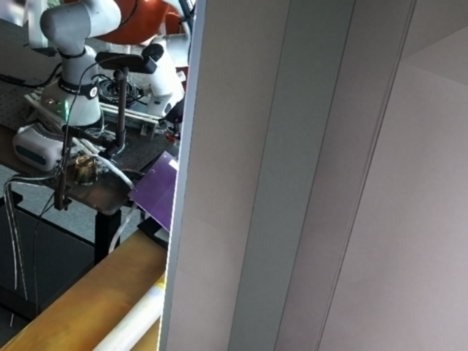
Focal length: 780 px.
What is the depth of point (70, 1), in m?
4.00
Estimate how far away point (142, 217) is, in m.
2.43
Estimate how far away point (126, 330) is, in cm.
194.1
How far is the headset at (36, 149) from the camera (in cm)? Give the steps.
True span: about 11.5 cm
Endpoints: (29, 164), (46, 130)
Span in pixels = sqrt((46 - 29)^2 + (164 - 130)^2) = 38 px
Distance = focal length * true span / span in pixels = 780 * 11.5 / 38 = 236.1 cm
